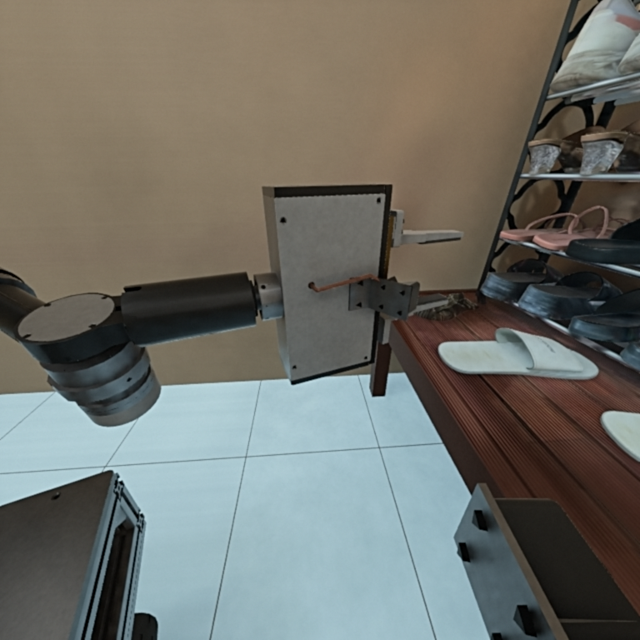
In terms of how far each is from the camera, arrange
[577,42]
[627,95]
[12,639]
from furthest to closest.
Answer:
[627,95] → [577,42] → [12,639]

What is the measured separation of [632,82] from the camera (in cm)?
46.2

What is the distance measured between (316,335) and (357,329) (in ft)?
0.122

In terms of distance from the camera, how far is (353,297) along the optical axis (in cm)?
20.6

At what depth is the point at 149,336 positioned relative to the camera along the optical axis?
167mm

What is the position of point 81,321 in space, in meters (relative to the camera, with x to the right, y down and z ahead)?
(-0.144, 0.001, 0.159)

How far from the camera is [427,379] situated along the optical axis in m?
0.501

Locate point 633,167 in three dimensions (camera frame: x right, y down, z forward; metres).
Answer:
(0.600, -0.291, 0.502)

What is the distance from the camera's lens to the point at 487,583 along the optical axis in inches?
2.42

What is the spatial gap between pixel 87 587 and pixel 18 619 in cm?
4.8

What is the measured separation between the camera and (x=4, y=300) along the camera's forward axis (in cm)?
21.3

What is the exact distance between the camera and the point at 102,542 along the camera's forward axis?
1.005 ft

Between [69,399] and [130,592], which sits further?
[130,592]

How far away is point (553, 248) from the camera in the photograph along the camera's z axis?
539 mm

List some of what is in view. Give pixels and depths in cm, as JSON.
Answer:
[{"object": "white slide", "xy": [535, 355], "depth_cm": 48.5}, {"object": "black slide", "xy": [602, 251], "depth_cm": 45.6}, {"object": "metal shoe rack", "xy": [545, 254], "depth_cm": 74.0}, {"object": "pink sandal", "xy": [562, 242], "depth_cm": 54.4}, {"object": "dark thick soled shoe", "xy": [542, 297], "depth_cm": 57.6}]

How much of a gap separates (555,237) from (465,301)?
9.13 inches

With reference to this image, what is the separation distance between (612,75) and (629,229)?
10.77 inches

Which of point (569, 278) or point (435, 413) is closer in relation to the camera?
point (435, 413)
